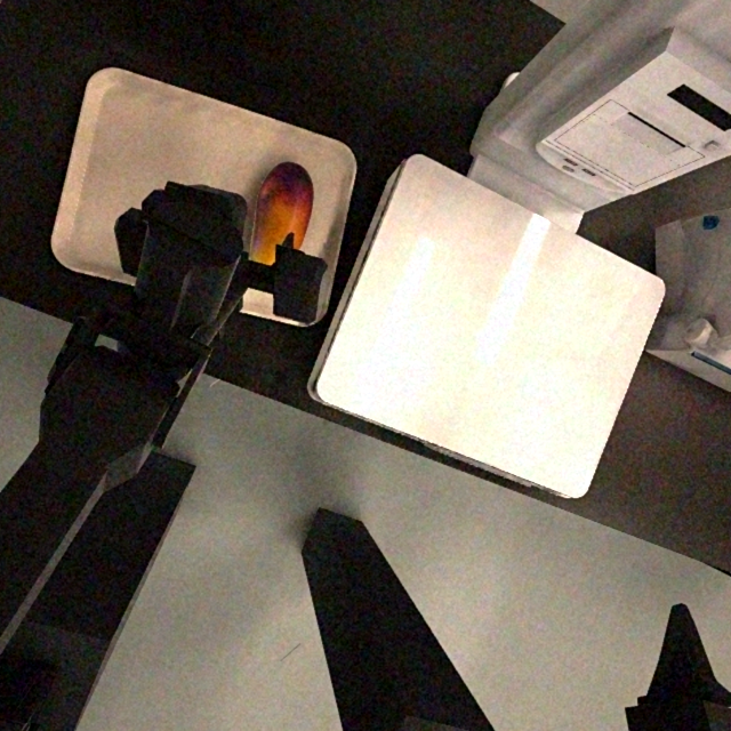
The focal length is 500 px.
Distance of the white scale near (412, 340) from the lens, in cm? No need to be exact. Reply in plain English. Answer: The depth of the white scale near (412, 340) is 56 centimeters.
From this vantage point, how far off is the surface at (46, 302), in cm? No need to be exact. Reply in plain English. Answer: Relative to the camera, the surface at (46, 302) sits at a depth of 56 centimeters.
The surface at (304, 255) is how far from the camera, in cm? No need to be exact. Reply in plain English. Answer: The camera is separated from the surface at (304, 255) by 43 centimeters.
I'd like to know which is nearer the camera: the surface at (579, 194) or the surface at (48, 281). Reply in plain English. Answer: The surface at (579, 194) and the surface at (48, 281) differ in depth, and the closer of them is the surface at (48, 281).
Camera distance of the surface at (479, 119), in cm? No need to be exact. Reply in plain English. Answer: The camera is separated from the surface at (479, 119) by 67 centimeters.
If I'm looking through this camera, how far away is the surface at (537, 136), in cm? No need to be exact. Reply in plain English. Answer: The distance between the camera and the surface at (537, 136) comes out to 57 centimeters.
